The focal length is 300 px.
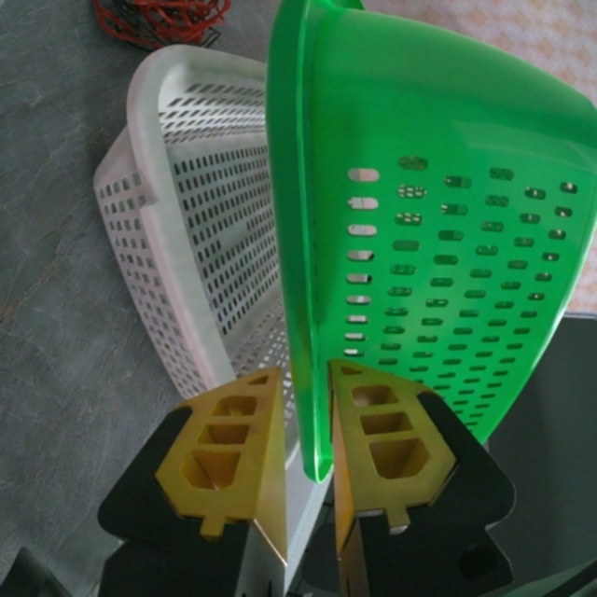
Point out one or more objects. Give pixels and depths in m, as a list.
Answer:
- red cable [199,7]: 0.140 m
- white plastic basket [185,63]: 0.088 m
- green plastic basket [348,107]: 0.059 m

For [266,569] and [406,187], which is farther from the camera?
[406,187]

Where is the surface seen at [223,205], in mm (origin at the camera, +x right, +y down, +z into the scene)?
(-73, -90, 277)

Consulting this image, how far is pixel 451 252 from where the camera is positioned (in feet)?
0.24

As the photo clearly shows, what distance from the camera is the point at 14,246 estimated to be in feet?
0.36

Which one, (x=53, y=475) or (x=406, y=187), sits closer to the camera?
(x=53, y=475)

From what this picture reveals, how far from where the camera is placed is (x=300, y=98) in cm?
4.7

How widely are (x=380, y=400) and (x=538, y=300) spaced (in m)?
0.06

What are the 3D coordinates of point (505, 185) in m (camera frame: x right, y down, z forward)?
(0.053, -0.029, 0.061)

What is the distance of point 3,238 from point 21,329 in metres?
0.05

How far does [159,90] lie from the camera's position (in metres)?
0.08

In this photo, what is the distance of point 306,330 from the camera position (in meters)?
0.08

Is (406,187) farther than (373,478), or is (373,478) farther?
(406,187)

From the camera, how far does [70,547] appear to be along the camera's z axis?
0.380 ft

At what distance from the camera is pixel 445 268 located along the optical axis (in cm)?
7.8

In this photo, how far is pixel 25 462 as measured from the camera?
0.349 ft

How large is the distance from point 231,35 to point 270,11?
0.511ft

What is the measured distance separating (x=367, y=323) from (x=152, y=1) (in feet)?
0.78
